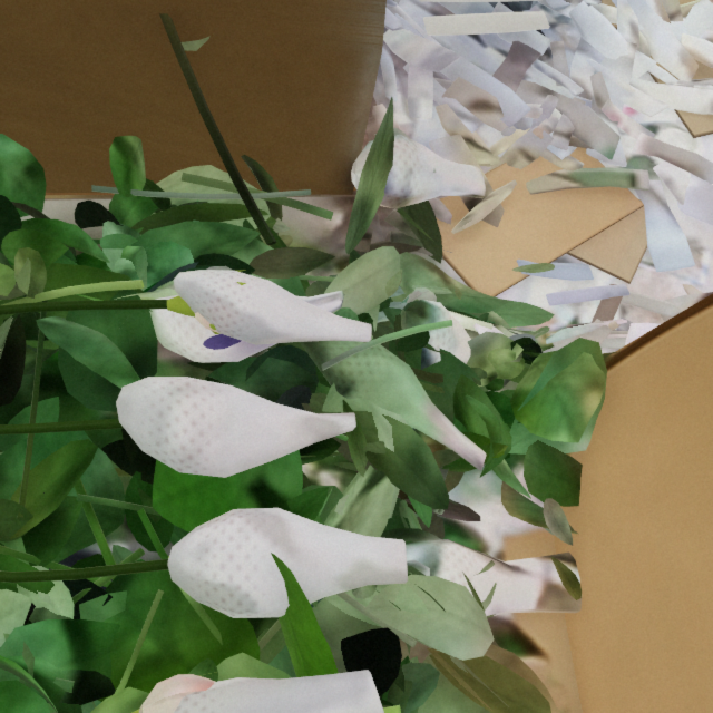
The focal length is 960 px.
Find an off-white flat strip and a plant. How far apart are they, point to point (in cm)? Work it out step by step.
Off-white flat strip: pixel (456, 23), depth ≈ 60.8 cm
Plant: pixel (158, 566), depth ≈ 33.1 cm
Gap across the image ≈ 31.2 cm
Depth gap = 60.8 - 33.1 = 27.7 cm
Straight-line distance = √(gap across the image² + depth gap²) = √(31.2² + 27.7²) = 41.7 cm
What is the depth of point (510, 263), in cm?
55.4
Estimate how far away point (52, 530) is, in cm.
38.2
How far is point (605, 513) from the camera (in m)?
0.437
